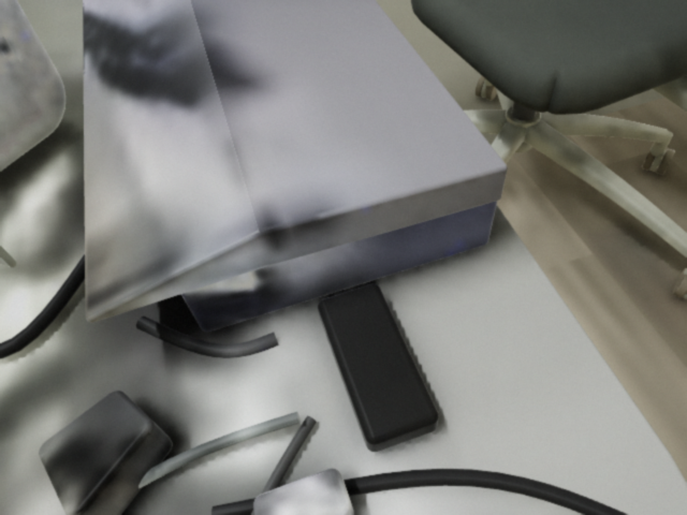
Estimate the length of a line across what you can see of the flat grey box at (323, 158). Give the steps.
True span ≈ 16.3 cm
Edges: (83, 161), (501, 157)
Apparent span = √((501 − 83)² + (161 − 157)²) = 418 px
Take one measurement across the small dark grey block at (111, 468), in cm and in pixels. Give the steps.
True span ≈ 3.3 cm
Edges: (67, 424), (136, 494)
Apparent span = √((136 − 67)² + (494 − 424)²) = 98 px
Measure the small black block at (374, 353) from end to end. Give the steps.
True span ≈ 5.7 cm
Edges: (351, 289), (406, 440)
Apparent span = √((406 − 351)² + (440 − 289)²) = 161 px
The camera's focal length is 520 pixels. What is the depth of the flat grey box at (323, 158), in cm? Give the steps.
Distance from the camera = focal length × true span / apparent span = 520 × 16.3 / 418 = 20.3 cm
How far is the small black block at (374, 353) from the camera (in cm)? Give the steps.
Distance from the camera = focal length × true span / apparent span = 520 × 5.7 / 161 = 18.4 cm
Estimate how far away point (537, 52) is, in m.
0.786
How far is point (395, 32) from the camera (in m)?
0.233
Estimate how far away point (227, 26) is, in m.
0.244
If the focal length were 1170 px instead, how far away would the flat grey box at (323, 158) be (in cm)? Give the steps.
Distance from the camera = focal length × true span / apparent span = 1170 × 16.3 / 418 = 45.6 cm
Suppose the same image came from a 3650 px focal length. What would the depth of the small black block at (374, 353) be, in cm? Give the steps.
Distance from the camera = focal length × true span / apparent span = 3650 × 5.7 / 161 = 129.2 cm
